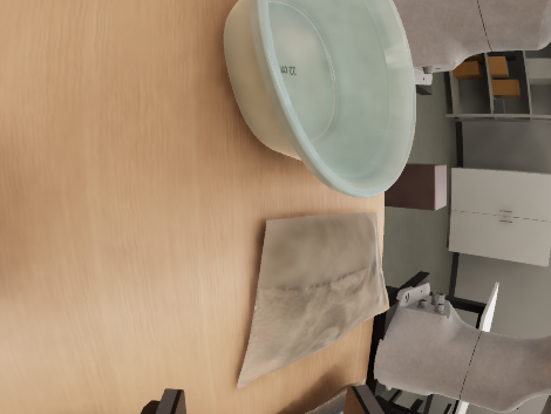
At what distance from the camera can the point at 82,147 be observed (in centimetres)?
17.2

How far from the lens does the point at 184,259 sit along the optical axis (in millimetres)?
228

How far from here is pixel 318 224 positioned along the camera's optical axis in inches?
12.21

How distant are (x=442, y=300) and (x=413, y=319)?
8.8cm

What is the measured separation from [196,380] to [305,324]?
0.366 feet

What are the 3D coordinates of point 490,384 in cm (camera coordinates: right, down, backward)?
(29.4, 22.4, -34.3)

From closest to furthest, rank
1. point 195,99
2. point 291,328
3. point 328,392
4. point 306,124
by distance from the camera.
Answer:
point 195,99 < point 291,328 < point 306,124 < point 328,392

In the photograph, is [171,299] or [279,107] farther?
[171,299]

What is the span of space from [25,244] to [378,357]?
1.528 feet

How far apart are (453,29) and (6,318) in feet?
1.700

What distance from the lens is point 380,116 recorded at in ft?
1.058

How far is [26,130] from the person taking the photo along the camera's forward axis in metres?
0.146

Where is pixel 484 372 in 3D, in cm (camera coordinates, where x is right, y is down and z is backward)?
(28.6, 21.0, -35.4)

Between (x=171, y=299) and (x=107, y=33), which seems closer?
(x=107, y=33)

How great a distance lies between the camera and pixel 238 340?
270mm

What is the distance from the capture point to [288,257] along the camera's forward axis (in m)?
0.279

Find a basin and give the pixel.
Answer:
(332, 62)

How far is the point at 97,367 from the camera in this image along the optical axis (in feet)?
0.590
